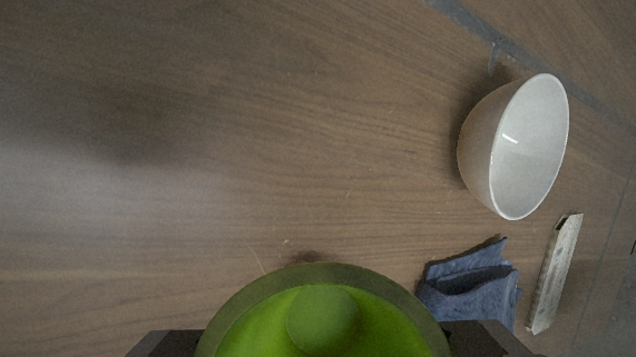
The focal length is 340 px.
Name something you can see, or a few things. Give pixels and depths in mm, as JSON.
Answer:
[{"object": "white bowl", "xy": [506, 135], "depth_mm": 381}]

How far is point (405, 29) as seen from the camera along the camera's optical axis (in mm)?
289

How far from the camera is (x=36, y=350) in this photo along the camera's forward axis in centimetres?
19.6

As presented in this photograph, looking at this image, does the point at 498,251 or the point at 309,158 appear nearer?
the point at 309,158

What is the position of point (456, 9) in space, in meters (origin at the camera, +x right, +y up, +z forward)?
(0.127, 0.156, 0.315)

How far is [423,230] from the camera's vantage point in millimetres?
362

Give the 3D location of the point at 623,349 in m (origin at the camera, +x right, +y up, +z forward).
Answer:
(0.774, -0.435, 0.842)

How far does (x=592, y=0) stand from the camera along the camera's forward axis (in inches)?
17.71

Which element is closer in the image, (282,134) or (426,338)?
(426,338)

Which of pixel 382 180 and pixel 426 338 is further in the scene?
pixel 382 180

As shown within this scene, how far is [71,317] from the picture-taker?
20.2 centimetres

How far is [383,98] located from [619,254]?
2.839 ft

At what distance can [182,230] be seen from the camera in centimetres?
22.5

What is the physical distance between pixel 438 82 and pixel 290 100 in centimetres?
15.9

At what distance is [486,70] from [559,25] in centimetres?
15.5

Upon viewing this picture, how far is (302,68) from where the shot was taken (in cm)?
24.5

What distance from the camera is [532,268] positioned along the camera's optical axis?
0.538 m

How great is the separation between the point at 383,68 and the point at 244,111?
0.414ft
